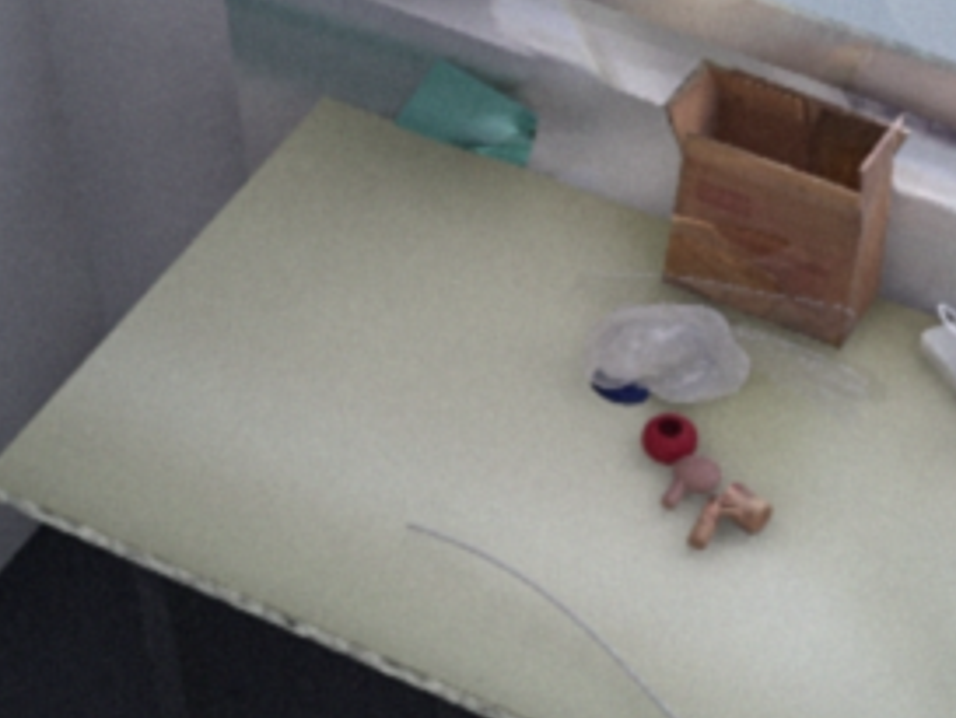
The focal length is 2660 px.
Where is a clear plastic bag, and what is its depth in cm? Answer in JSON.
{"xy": [670, 348], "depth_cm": 241.8}
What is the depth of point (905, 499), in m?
2.364
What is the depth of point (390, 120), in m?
2.716
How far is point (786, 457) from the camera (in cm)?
239.8
